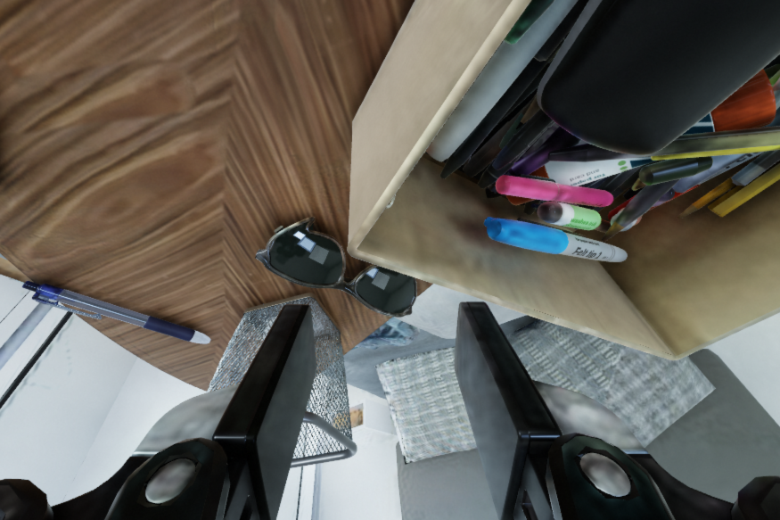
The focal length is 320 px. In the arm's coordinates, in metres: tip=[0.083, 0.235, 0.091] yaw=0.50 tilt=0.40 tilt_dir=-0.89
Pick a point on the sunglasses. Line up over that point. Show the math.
Sunglasses: pixel (326, 254)
Going straight down, the gripper lands at: (366, 129)
Error right in the picture ~ -0.032 m
Error up in the picture ~ -0.088 m
Picture right, in the arm's axes = (cos(yaw), sin(yaw)) = (cos(0.50), sin(0.50)) = (0.878, 0.479)
Picture up, in the arm's axes = (-sin(yaw), cos(yaw)) = (-0.479, 0.878)
Move = error right * picture right + error up * picture up = -0.032 * (0.878, 0.479) + (-0.088) * (-0.479, 0.878) = (0.014, -0.093) m
Goal = tip + move = (0.083, 0.235) + (0.014, -0.093) = (0.097, 0.142) m
Length of the move = sqrt(0.014**2 + (-0.093)**2) = 0.094 m
Lined up before the move (within 0.02 m)? 0.094 >= 0.02, so no
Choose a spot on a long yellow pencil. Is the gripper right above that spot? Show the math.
Long yellow pencil: pixel (760, 180)
Going straight down, the gripper lands at: (366, 129)
Error right in the picture ~ 0.191 m
Error up in the picture ~ -0.007 m
Picture right, in the arm's axes = (cos(yaw), sin(yaw)) = (cos(0.50), sin(0.50)) = (0.878, 0.479)
Picture up, in the arm's axes = (-sin(yaw), cos(yaw)) = (-0.479, 0.878)
Move = error right * picture right + error up * picture up = 0.191 * (0.878, 0.479) + (-0.007) * (-0.479, 0.878) = (0.171, 0.085) m
Goal = tip + move = (0.083, 0.235) + (0.171, 0.085) = (0.254, 0.320) m
Length of the move = sqrt(0.171**2 + 0.085**2) = 0.191 m
Lined up (within 0.02 m)? 0.191 >= 0.02, so no
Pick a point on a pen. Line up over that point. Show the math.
Pen: pixel (113, 312)
Going straight down, the gripper lands at: (366, 129)
Error right in the picture ~ -0.219 m
Error up in the picture ~ -0.153 m
Picture right, in the arm's axes = (cos(yaw), sin(yaw)) = (cos(0.50), sin(0.50)) = (0.878, 0.479)
Picture up, in the arm's axes = (-sin(yaw), cos(yaw)) = (-0.479, 0.878)
Move = error right * picture right + error up * picture up = -0.219 * (0.878, 0.479) + (-0.153) * (-0.479, 0.878) = (-0.119, -0.239) m
Goal = tip + move = (0.083, 0.235) + (-0.119, -0.239) = (-0.036, -0.004) m
Length of the move = sqrt((-0.119)**2 + (-0.239)**2) = 0.267 m
Lined up before the move (within 0.02 m)? 0.267 >= 0.02, so no
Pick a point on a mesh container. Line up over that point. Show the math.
Mesh container: pixel (305, 461)
Going straight down, the gripper lands at: (366, 129)
Error right in the picture ~ -0.061 m
Error up in the picture ~ -0.233 m
Picture right, in the arm's axes = (cos(yaw), sin(yaw)) = (cos(0.50), sin(0.50)) = (0.878, 0.479)
Picture up, in the arm's axes = (-sin(yaw), cos(yaw)) = (-0.479, 0.878)
Move = error right * picture right + error up * picture up = -0.061 * (0.878, 0.479) + (-0.233) * (-0.479, 0.878) = (0.058, -0.234) m
Goal = tip + move = (0.083, 0.235) + (0.058, -0.234) = (0.141, 0.001) m
Length of the move = sqrt(0.058**2 + (-0.234)**2) = 0.241 m
Lined up before the move (within 0.02 m)? 0.241 >= 0.02, so no
